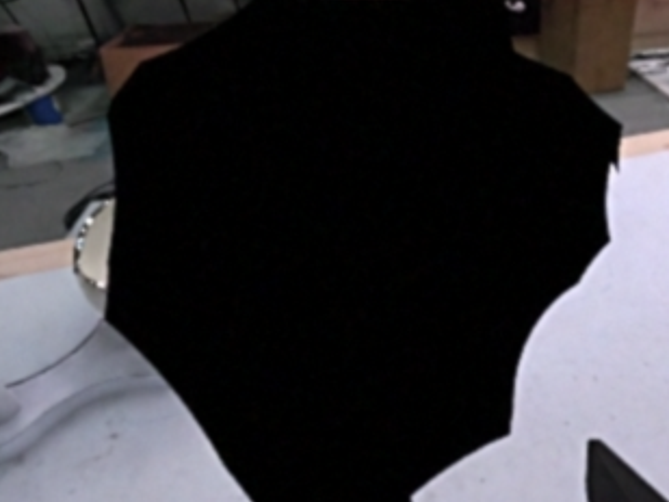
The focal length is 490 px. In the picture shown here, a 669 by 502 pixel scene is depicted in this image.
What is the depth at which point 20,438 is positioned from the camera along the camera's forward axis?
412mm

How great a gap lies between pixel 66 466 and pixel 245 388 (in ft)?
1.404

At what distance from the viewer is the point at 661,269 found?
381mm

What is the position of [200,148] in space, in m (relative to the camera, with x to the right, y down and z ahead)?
(-0.004, -0.004, 0.019)

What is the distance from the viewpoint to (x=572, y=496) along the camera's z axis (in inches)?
10.86

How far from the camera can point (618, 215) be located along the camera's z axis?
451 mm

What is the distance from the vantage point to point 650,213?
0.441 meters

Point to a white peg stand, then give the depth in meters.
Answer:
(98, 362), 0.448 meters

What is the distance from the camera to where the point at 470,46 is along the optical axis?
1.7 centimetres

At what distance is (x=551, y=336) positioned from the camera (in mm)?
363

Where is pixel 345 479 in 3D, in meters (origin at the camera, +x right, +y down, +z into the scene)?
(0.001, 0.007, 0.017)

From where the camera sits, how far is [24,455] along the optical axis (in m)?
0.416
